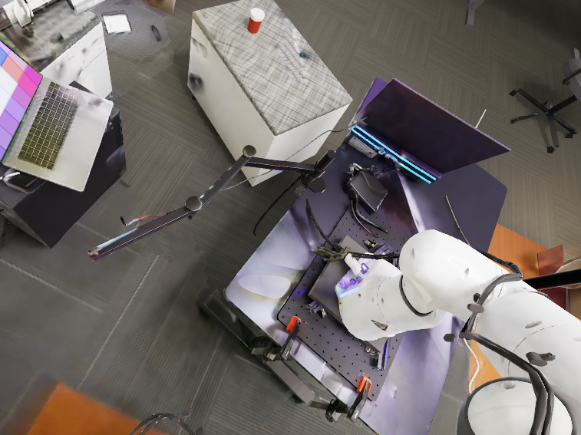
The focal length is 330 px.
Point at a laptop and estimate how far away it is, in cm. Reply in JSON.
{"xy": [417, 119], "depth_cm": 91.1}
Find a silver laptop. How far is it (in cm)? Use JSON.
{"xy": [57, 149], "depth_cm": 109.7}
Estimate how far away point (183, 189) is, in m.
1.793
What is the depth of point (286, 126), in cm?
141.8
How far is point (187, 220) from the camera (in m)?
1.722
